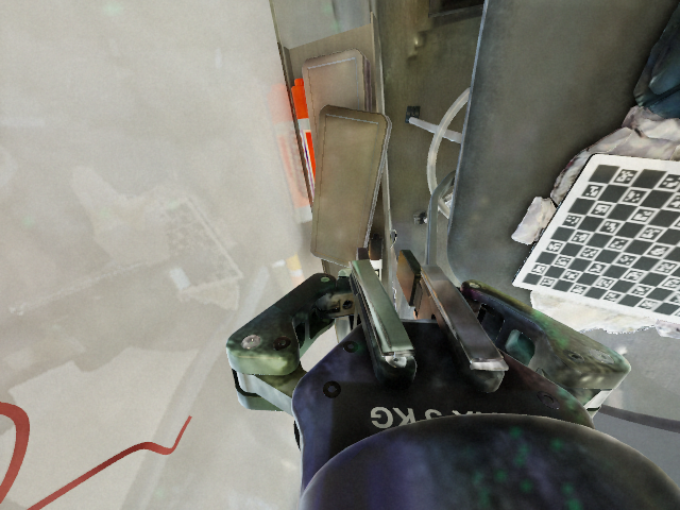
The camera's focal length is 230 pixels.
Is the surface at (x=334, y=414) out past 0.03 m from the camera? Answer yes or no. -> Yes
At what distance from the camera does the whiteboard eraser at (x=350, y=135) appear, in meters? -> 0.170 m
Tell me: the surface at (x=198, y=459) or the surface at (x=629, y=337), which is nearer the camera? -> The surface at (x=198, y=459)
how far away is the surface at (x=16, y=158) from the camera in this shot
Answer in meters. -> 0.065 m
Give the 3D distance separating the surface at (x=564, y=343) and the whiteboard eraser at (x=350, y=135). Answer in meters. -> 0.163 m
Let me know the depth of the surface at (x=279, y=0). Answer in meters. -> 0.197 m
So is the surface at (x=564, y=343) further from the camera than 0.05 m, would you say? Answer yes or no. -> Yes
